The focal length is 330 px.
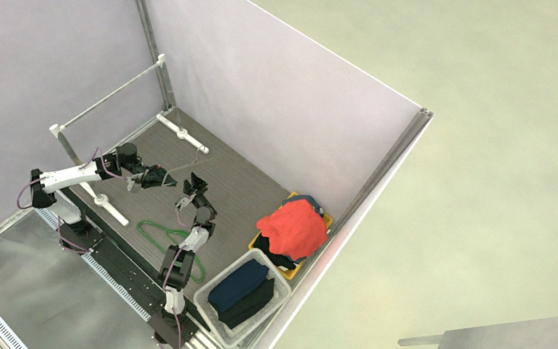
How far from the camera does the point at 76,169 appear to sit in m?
1.180

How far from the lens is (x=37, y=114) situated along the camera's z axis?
135.3 centimetres

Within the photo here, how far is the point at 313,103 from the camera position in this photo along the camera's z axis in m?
1.154

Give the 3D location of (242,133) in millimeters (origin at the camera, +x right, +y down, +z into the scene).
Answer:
(-181, -202, 1644)

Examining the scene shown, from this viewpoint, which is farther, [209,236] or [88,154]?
[88,154]

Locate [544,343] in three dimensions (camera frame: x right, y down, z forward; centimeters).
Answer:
(86.3, 54.9, 107.1)

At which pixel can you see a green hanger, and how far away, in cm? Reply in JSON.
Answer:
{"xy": [183, 232], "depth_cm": 157.6}

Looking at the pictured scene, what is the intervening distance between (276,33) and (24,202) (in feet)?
4.722

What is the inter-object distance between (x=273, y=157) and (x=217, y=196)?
0.359 meters

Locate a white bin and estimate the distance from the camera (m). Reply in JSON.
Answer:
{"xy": [199, 301], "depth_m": 1.370}

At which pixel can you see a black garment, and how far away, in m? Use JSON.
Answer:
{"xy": [243, 312], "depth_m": 1.391}

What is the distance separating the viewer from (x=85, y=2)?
1.238m

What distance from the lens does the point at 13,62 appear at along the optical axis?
3.817 feet

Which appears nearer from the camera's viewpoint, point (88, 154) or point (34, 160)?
point (34, 160)

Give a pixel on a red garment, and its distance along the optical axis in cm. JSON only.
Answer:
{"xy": [297, 230], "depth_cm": 147.0}

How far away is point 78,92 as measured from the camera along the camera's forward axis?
144.9 cm

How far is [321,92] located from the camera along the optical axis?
3.576 ft

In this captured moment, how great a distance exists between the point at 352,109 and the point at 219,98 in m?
0.731

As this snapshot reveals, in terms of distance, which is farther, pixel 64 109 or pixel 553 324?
pixel 64 109

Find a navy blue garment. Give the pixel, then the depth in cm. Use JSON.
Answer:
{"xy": [230, 296], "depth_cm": 140.2}

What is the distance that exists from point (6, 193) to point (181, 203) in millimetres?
857

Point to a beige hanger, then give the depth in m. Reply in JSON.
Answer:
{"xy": [200, 162], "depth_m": 1.417}

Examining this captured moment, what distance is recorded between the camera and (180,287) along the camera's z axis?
1.110m
